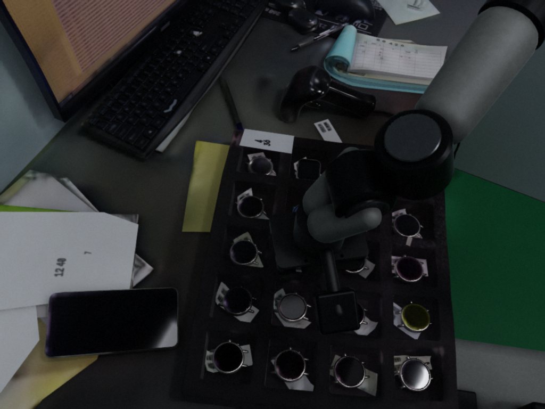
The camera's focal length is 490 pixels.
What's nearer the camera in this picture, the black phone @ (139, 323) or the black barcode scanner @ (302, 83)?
the black phone
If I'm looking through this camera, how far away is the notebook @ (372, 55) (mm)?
around 930 millimetres
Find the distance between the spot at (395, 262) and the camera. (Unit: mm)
around 704 millimetres
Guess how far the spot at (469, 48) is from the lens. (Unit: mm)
around 427 millimetres
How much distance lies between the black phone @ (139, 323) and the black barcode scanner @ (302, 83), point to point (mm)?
around 445 millimetres
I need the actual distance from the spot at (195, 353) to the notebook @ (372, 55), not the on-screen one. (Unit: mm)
around 634 millimetres
